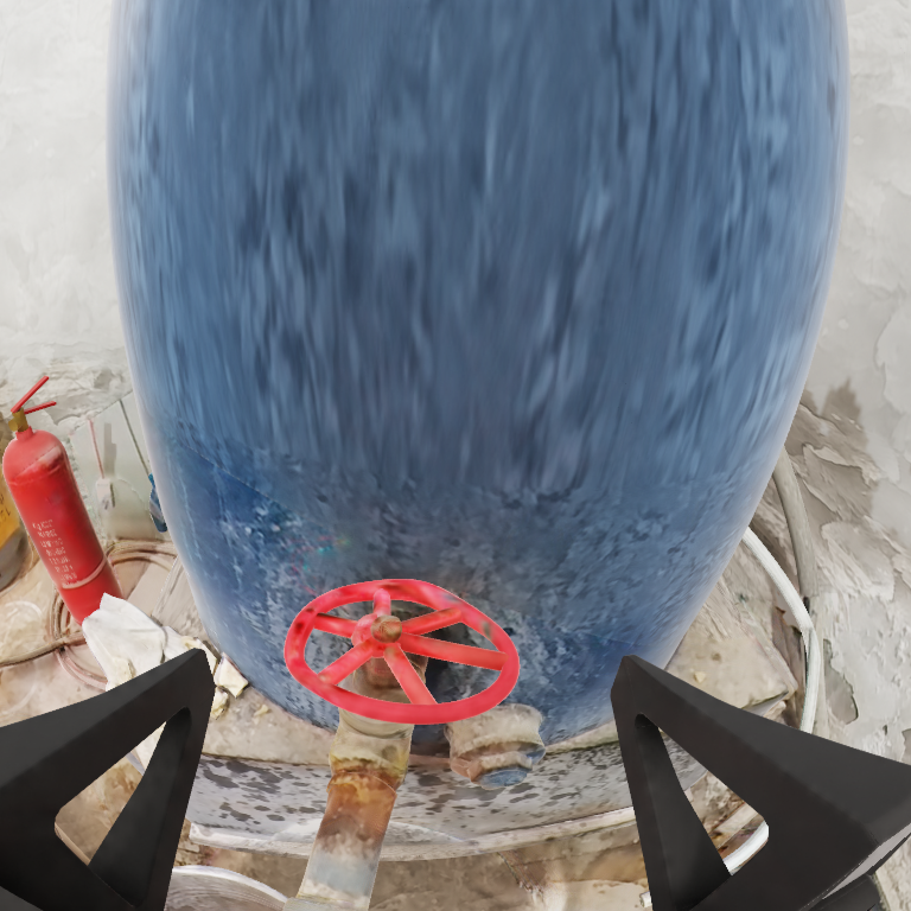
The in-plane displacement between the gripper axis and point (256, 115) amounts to 2.2 in left and 6.0 in up.
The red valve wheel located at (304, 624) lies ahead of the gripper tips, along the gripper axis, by 1.9 in.
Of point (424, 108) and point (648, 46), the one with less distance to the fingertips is point (424, 108).
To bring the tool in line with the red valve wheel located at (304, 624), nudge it left.
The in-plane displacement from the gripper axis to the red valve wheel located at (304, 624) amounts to 1.5 in left and 0.8 in down.
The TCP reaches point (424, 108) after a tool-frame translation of 0.1 in right, 5.7 in up and 2.6 in forward.
